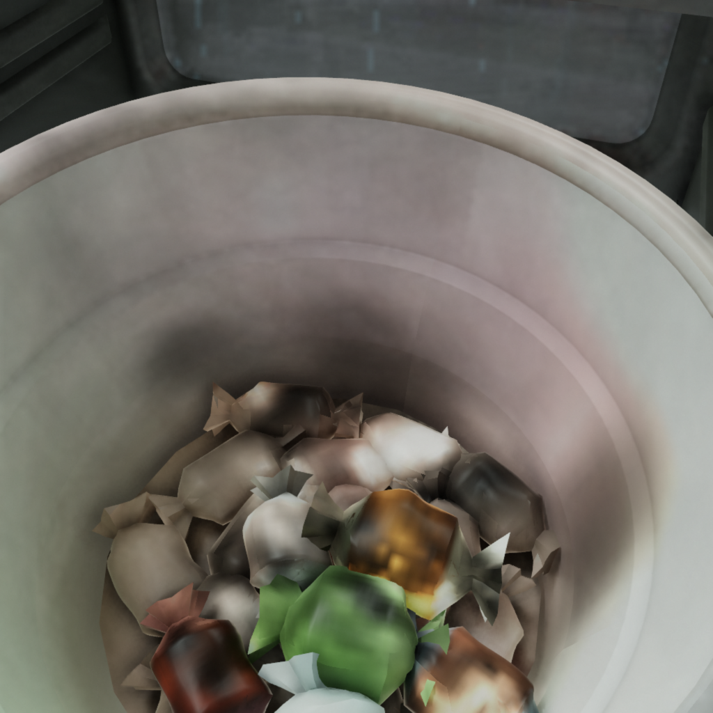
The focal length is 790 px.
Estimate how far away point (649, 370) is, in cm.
7.7
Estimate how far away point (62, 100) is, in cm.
36.8
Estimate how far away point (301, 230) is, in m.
0.096
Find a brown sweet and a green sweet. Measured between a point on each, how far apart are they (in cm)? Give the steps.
Brown sweet: at (433, 540), depth: about 8.1 cm
Green sweet: at (341, 602), depth: about 7.7 cm
Gap in the image plane: about 1.1 cm
Depth gap = 8.1 - 7.7 = 0.4 cm
Total distance = sqrt(gap in the image plane^2 + depth gap^2) = sqrt(1.1^2 + 0.4^2) = 1.2 cm
